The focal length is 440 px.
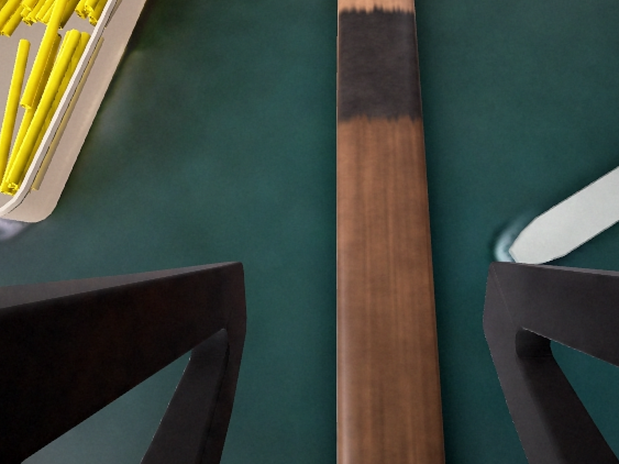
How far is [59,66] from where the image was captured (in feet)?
0.512

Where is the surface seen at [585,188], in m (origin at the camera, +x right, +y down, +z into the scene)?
(0.081, -0.013, 0.126)

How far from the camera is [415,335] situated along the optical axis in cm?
11.5

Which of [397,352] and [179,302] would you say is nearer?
[179,302]

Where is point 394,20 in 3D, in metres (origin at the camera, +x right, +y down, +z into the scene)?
(0.028, -0.070, 0.142)

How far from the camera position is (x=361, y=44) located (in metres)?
0.140

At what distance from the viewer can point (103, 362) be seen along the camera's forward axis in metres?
0.038

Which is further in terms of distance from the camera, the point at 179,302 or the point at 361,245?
the point at 361,245

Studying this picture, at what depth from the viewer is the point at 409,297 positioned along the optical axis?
0.118 meters

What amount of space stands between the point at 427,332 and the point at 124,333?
9.1 centimetres

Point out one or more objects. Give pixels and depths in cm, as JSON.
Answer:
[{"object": "thin yellow stick", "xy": [21, 62], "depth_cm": 16.7}, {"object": "brown wooden stick", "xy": [388, 353], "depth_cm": 11.5}]

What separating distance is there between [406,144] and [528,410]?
8.2 cm

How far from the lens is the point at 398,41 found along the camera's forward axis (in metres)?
0.140

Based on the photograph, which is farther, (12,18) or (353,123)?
(12,18)

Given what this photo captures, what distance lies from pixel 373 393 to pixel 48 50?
0.159 meters

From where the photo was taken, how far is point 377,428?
0.361 feet

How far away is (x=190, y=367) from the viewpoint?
0.072 m
